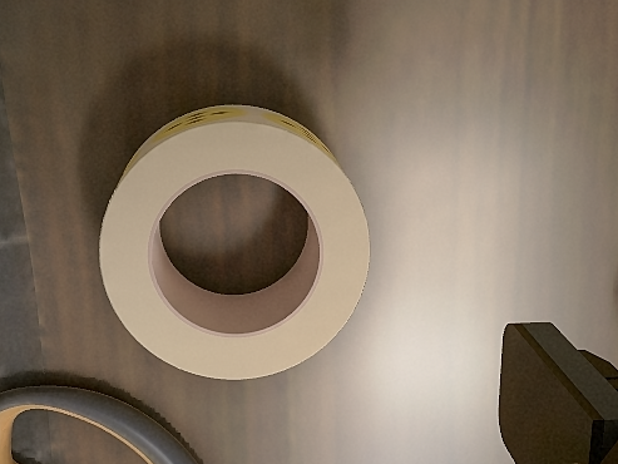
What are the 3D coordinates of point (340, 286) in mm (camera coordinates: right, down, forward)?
(7, 13, 211)

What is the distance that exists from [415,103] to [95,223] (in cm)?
8.8

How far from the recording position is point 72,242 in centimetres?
23.0

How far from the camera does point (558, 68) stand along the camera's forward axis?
0.23m

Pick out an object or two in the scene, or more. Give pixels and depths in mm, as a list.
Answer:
- white tape roll [326,289]: 211 mm

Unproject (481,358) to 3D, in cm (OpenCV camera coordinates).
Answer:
(4.9, 3.5, 25.0)

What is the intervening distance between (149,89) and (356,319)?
83mm

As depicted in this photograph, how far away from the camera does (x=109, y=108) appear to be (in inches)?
8.72

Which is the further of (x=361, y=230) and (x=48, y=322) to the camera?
(x=48, y=322)

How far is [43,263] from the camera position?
23.1cm

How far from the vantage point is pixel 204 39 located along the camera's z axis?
0.22 m

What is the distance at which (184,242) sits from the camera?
0.764 ft

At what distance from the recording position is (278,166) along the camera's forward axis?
202mm

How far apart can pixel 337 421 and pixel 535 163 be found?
90 mm

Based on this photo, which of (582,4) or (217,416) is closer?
(582,4)

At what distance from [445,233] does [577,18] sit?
0.212 feet

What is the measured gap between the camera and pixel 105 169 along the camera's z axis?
226 mm
